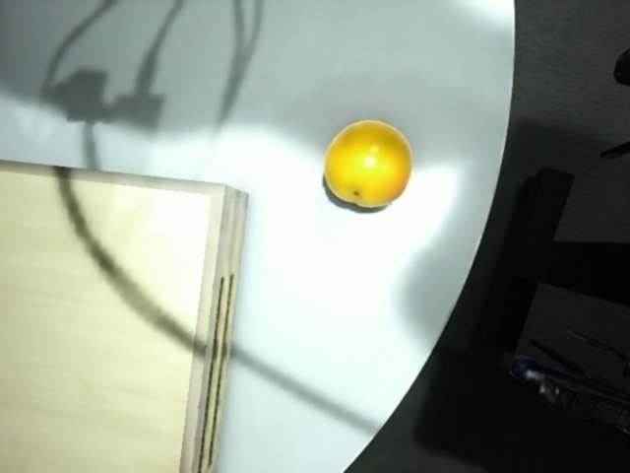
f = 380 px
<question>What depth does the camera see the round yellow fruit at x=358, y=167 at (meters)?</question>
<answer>0.240 m</answer>
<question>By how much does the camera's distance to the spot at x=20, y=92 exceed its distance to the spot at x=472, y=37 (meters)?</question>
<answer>0.053 m</answer>
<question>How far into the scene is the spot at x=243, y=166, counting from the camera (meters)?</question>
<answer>0.309 m</answer>
